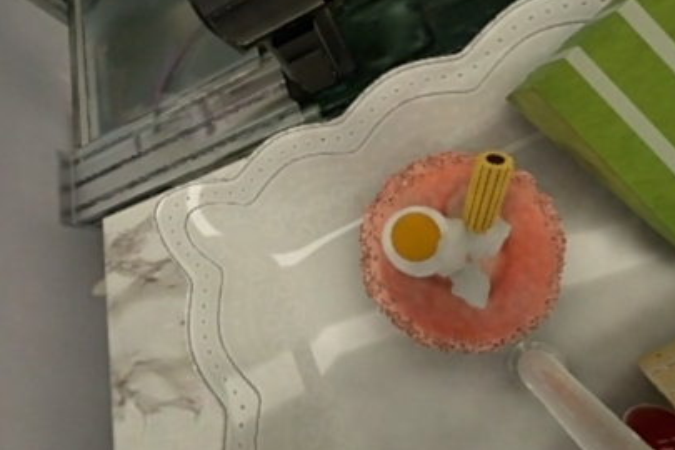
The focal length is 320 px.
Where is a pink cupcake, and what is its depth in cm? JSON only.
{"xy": [469, 234], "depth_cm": 7.2}
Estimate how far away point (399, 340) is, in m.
0.10
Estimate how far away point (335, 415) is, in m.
0.10
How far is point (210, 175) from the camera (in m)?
0.31
